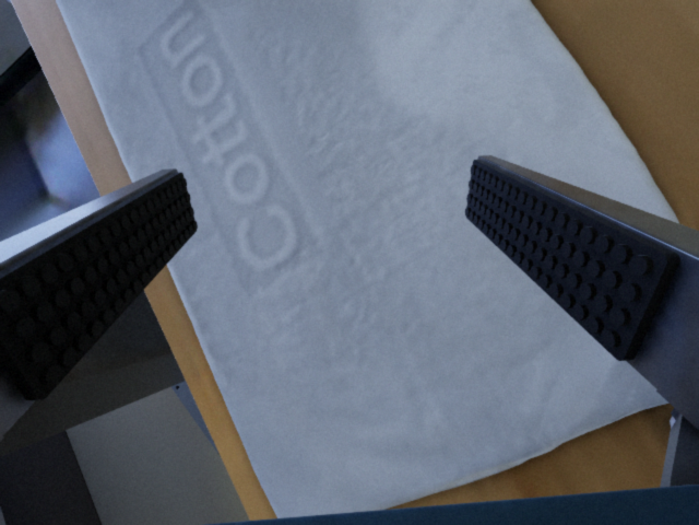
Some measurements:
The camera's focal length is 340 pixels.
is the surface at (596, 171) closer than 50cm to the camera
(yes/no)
Yes
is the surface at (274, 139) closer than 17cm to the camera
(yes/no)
No
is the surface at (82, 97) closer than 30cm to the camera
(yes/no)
No
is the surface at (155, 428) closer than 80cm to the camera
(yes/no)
No
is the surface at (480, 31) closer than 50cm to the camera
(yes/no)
Yes
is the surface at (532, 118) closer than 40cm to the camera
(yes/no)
Yes
